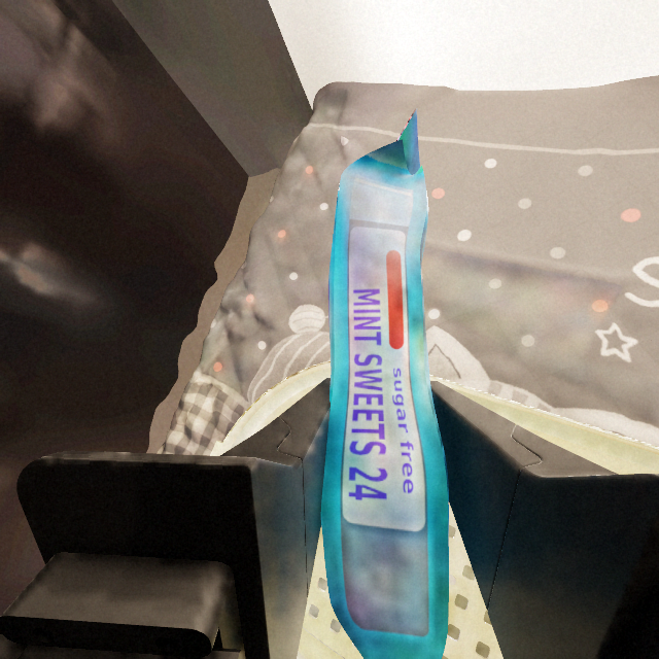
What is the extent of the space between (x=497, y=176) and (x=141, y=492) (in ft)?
0.996

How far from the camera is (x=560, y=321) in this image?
214mm

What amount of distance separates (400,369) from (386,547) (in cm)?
4.1

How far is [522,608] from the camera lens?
0.184 feet

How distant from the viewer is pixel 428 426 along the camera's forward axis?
0.263 feet

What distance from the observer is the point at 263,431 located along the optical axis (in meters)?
0.068

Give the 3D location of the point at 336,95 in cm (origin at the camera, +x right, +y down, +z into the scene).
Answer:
(0.7, -23.8, 32.7)

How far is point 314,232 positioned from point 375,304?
0.226 meters

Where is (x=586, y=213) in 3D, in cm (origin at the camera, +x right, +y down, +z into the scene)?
(18.3, -8.2, 22.8)

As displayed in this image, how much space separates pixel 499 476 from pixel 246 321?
26.0 cm

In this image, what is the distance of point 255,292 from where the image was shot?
299 millimetres

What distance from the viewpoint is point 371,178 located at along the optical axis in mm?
99

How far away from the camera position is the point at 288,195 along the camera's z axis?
31.6cm

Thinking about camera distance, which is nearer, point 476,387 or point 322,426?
point 322,426

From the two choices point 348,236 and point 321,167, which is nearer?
point 348,236

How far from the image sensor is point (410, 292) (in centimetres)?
8.7

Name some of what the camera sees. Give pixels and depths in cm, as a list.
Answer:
- blue package (377, 605): 7.1 cm

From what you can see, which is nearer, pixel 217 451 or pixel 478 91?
pixel 217 451
